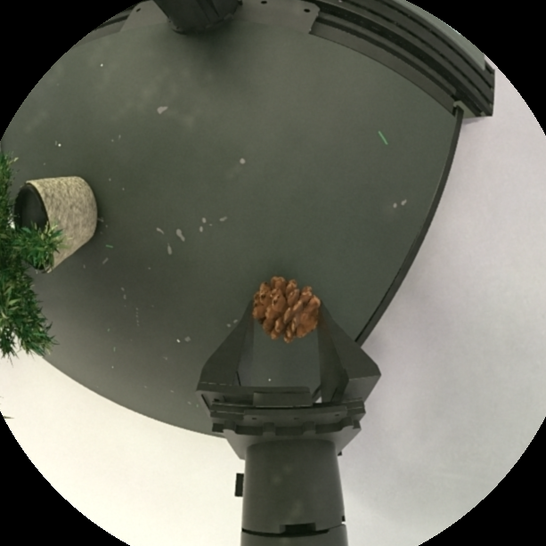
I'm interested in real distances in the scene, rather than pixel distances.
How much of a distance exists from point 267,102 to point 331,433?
0.729 feet

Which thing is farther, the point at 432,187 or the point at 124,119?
the point at 432,187

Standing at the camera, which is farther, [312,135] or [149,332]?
[149,332]

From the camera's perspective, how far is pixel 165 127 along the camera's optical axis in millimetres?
132

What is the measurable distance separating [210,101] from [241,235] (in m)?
0.120

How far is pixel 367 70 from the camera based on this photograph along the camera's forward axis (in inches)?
4.20

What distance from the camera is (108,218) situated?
165mm

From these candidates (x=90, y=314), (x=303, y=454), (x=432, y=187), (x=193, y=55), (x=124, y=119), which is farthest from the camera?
(x=90, y=314)

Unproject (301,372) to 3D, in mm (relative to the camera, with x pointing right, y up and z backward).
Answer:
(38, -135, -261)

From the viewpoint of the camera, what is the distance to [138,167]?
146 millimetres

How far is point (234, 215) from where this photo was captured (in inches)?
6.66

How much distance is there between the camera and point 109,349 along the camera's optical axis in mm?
255

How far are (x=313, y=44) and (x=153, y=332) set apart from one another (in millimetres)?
350

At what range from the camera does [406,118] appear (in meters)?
0.125

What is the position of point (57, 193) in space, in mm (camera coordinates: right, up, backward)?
(-183, 68, -102)

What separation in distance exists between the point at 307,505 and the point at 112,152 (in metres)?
0.288

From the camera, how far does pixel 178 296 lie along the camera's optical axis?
205 millimetres
